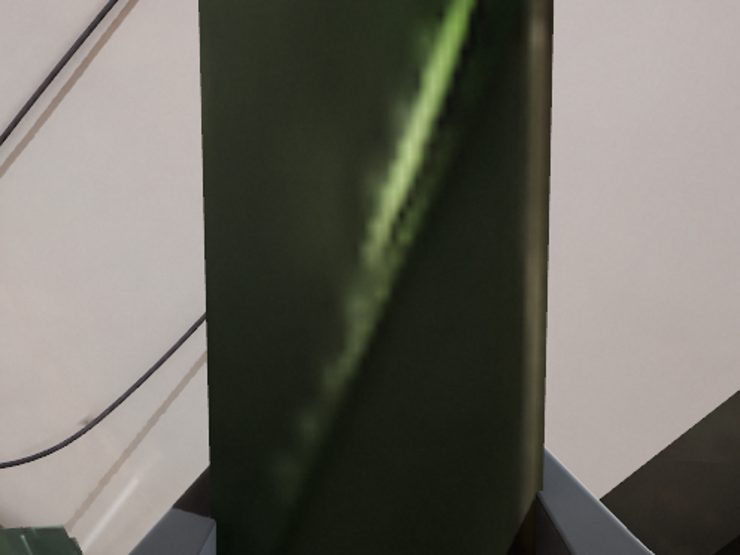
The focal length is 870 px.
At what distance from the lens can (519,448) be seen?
0.296 ft

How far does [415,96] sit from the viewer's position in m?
0.086

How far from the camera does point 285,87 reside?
8.6cm

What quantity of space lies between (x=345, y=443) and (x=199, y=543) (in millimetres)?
17

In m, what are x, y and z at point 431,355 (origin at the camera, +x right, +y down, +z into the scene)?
(0.006, 0.008, 0.089)

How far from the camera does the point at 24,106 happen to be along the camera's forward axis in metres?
0.716

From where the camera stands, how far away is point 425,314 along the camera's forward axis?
0.088m

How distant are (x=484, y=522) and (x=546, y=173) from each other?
0.121 ft

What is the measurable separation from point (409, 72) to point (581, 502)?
0.152 ft

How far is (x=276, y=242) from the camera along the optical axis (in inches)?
3.44

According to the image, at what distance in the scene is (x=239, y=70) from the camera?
85 mm

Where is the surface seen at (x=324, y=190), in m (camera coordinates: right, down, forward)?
(-0.005, -0.009, 0.087)

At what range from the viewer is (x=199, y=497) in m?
0.096

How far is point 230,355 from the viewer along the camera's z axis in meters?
0.089

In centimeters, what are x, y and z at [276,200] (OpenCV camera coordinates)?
(-0.9, -0.8, 8.7)

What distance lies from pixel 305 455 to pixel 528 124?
1.60 inches

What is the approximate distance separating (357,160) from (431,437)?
29 millimetres
